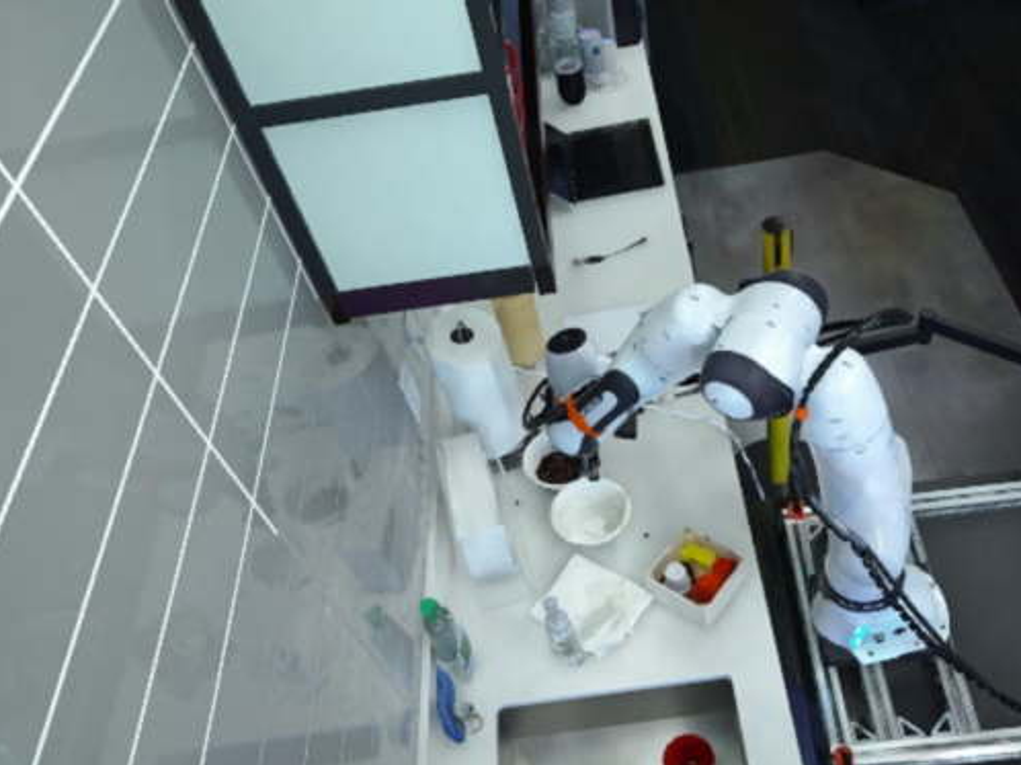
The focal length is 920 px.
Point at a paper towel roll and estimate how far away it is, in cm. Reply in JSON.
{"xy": [472, 388], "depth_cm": 173.1}
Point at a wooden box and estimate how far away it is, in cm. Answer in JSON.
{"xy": [669, 599], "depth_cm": 165.0}
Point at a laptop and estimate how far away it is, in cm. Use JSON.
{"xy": [614, 158], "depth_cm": 255.5}
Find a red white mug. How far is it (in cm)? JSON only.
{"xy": [700, 757], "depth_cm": 163.4}
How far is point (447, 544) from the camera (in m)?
1.806
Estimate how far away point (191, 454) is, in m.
0.894
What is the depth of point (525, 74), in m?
1.643
